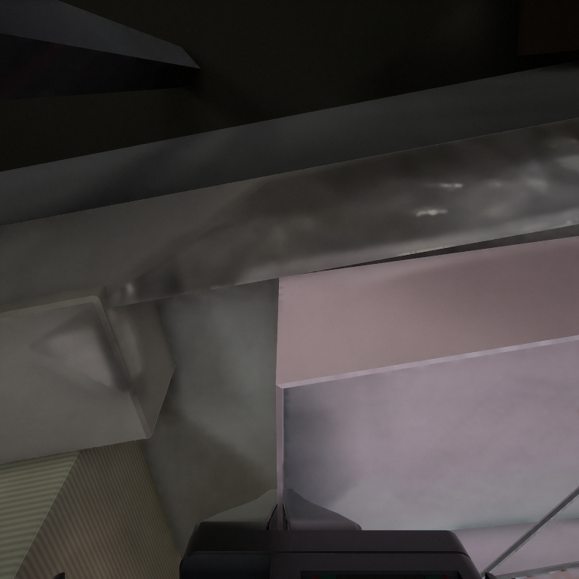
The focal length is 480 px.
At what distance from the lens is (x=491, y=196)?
196 mm

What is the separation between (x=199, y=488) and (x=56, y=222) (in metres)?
0.189

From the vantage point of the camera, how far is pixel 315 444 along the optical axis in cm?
22.8

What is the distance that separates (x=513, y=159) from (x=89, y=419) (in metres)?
0.218

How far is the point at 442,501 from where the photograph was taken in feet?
0.803

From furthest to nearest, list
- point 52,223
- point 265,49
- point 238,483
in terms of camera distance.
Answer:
point 265,49 > point 238,483 > point 52,223

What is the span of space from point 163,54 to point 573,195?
1.725ft

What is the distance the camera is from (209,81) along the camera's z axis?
2.732 feet

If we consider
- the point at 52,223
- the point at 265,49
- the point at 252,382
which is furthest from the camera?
the point at 265,49

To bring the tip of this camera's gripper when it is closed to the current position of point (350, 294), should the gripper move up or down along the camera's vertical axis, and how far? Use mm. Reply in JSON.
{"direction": "up", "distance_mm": 85}

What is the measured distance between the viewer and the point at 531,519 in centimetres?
25.1

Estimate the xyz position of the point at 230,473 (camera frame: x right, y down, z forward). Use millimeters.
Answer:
(-38, 119, 307)

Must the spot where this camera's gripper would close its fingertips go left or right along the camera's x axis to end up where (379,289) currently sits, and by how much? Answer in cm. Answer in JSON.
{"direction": "right", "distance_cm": 3.5}

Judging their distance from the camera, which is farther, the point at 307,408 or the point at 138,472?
the point at 138,472

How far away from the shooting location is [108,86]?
1.413ft

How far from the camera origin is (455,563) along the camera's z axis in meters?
0.106

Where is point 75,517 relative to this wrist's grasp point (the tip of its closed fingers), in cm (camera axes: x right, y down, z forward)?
(-9.0, 1.2, 1.2)

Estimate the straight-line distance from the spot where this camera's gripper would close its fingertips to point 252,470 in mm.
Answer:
118

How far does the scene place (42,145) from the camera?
86.7 centimetres

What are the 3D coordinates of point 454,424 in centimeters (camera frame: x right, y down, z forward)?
(7.7, 6.3, 22.3)

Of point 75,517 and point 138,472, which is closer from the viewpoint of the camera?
point 75,517

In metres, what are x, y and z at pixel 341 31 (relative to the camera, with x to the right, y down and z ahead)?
(0.087, -0.437, 0.808)

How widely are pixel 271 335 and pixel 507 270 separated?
0.445ft

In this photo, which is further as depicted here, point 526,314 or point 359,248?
point 359,248

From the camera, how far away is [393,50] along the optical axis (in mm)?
822

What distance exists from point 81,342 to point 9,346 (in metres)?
0.029
